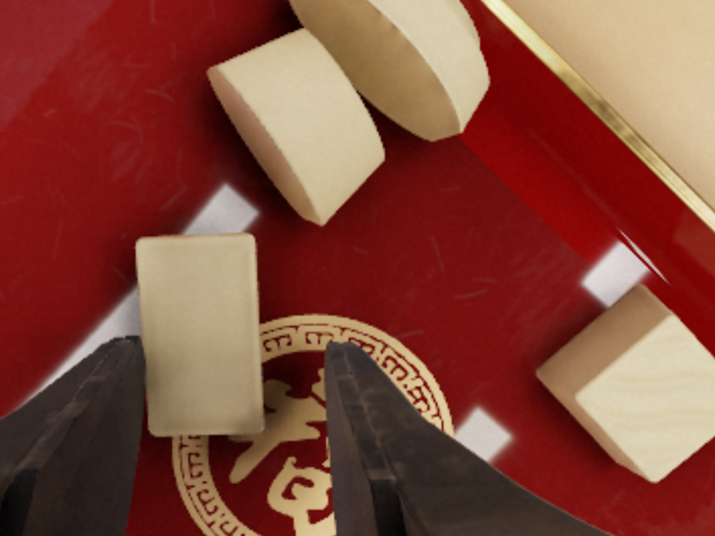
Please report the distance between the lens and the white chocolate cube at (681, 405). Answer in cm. Close to 15.8 cm.
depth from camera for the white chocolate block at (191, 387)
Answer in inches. The white chocolate block at (191, 387) sits about 5.9 in away.
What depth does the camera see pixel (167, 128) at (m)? The camera is 0.154 m from pixel (167, 128).
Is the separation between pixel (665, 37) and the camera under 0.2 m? Yes.
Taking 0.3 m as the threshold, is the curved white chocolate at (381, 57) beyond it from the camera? No.
